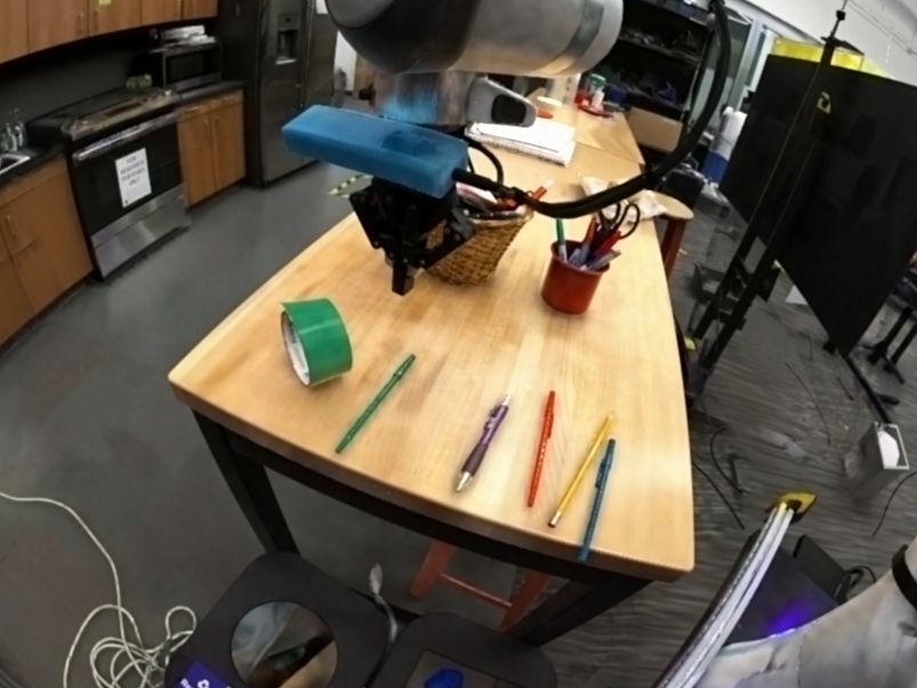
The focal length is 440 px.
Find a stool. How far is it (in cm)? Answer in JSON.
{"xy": [529, 586], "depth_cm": 86.9}
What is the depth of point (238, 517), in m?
1.205
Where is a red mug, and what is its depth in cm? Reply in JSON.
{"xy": [561, 288], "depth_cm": 60.8}
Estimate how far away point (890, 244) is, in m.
0.869
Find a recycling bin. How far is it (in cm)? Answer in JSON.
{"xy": [211, 681], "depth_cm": 46.6}
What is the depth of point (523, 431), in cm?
45.4
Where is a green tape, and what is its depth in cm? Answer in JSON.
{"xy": [303, 320], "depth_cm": 39.9}
